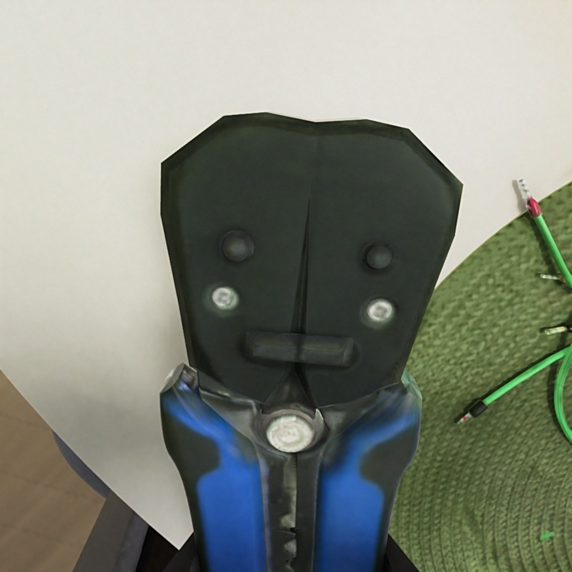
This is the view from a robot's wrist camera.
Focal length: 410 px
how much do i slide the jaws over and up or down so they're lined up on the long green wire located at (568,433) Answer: right 0.124 meters; up 0.003 meters
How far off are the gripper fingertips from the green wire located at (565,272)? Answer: 0.135 meters
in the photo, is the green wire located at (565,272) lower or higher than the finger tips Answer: higher
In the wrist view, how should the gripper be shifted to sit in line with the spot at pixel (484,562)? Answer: right 0.102 meters; down 0.078 meters
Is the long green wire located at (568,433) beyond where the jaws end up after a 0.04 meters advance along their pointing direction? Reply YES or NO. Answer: YES
